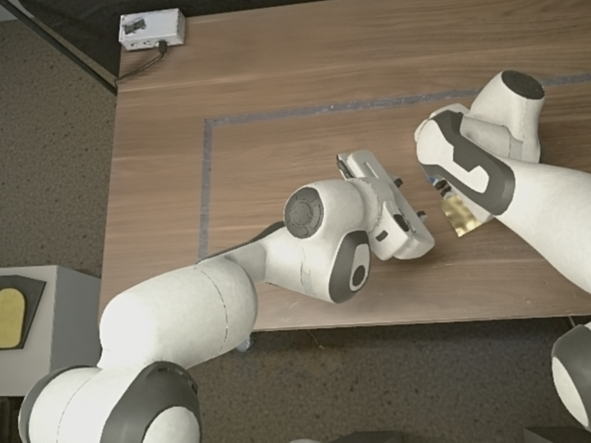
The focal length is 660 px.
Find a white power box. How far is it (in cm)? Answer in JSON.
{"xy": [169, 31], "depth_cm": 150.3}
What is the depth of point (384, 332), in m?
2.100
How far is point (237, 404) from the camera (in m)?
2.104
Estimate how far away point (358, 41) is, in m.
1.465
